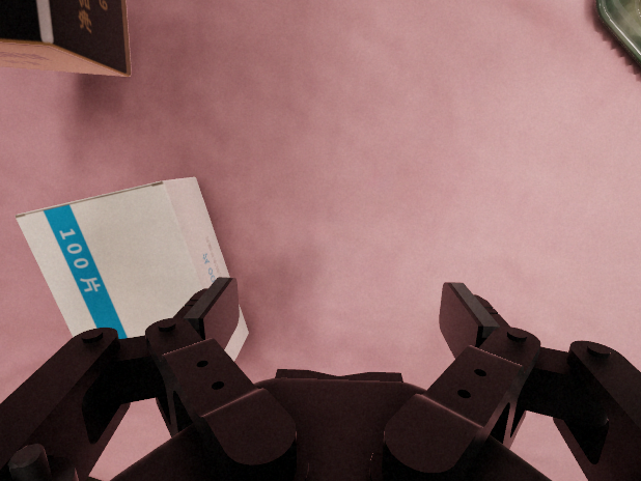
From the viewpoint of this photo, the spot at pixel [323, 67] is 9 inches away.
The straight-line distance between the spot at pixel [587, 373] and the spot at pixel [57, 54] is 8 inches.
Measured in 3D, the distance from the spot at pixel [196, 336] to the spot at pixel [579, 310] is 11 inches.
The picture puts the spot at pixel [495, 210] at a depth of 10 inches.
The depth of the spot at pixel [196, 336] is 4 inches.
